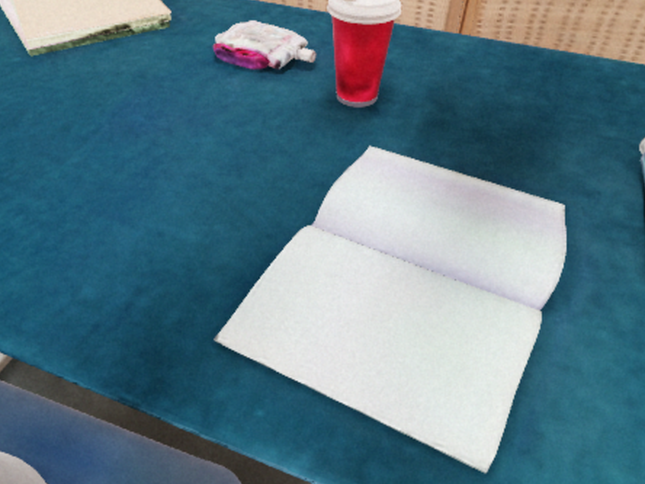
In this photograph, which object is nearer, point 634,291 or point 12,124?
point 634,291

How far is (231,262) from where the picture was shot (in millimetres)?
441

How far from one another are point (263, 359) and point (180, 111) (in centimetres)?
37.0

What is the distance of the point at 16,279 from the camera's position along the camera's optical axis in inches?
16.53

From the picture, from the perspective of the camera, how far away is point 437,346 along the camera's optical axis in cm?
37.0

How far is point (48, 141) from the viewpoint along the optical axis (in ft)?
1.848

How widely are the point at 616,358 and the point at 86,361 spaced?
389 millimetres

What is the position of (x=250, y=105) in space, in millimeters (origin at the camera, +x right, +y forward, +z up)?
(-89, 630, 168)

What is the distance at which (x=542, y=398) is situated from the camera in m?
0.358

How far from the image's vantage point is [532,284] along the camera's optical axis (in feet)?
1.351

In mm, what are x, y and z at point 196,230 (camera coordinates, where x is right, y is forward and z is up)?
(-116, 468, 11)

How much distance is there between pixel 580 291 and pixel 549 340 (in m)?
0.064

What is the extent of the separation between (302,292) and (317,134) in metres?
0.247

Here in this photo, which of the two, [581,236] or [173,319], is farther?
[581,236]

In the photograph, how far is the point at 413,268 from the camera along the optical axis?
425 millimetres

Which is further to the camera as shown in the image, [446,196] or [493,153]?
[493,153]

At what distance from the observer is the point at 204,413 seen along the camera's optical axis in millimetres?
342
